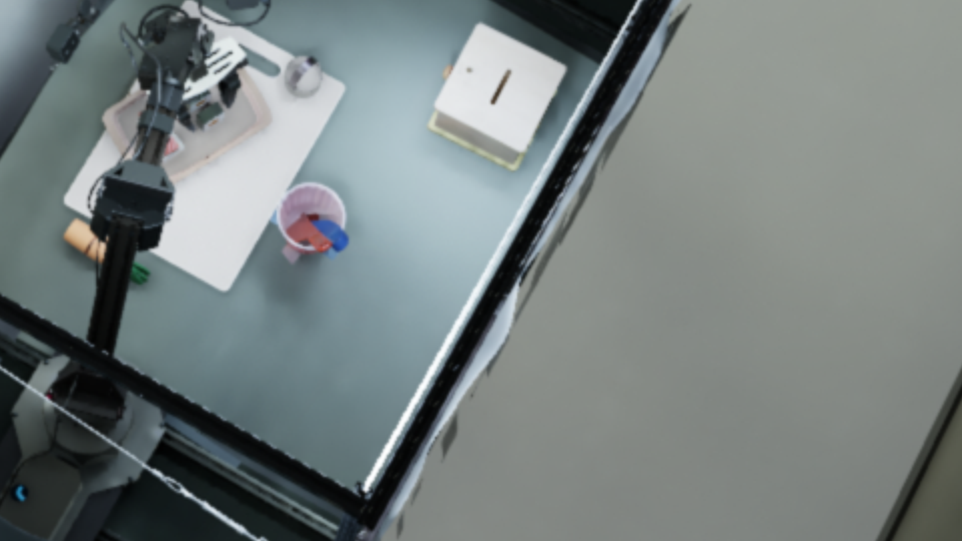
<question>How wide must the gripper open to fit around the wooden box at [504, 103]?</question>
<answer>around 0.17m</answer>
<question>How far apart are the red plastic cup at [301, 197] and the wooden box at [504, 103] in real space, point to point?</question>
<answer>around 0.33m</answer>
